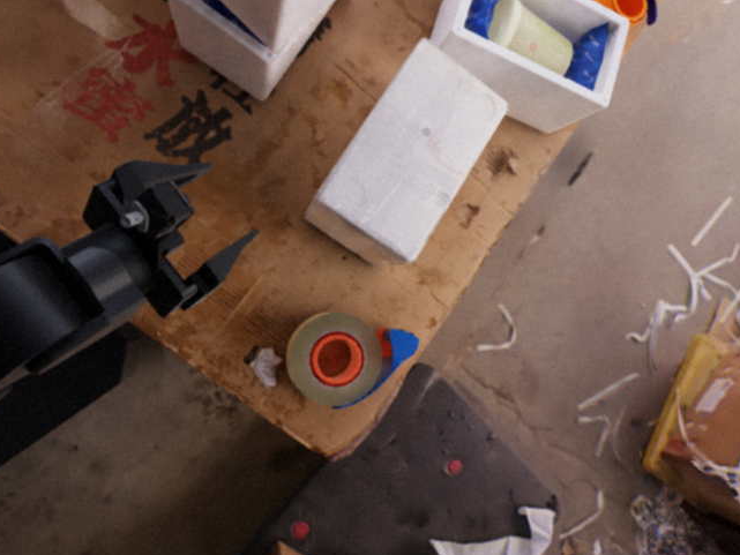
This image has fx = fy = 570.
Q: quick check: the white strip at pixel (539, 525) or the white foam box at pixel (378, 194) closer to cam?
A: white foam box
Q: depth of the surface at (70, 367)
[m] Number only.
A: 1.23
Q: Estimate how far from the lens the surface at (326, 227) is. [m] Number only.
A: 0.81
Q: the depth at the surface at (316, 328), in m? Number only.
A: 0.78
Q: Estimate the distance between the camera and the surface at (314, 525). [m] Number only.
A: 1.36
Q: Tell me which of the surface at (466, 553) and the surface at (216, 31) sits nearer to the lens.
A: surface at (216, 31)
Q: How far from the camera would you say the surface at (88, 379) is, in m? Number only.
A: 1.24
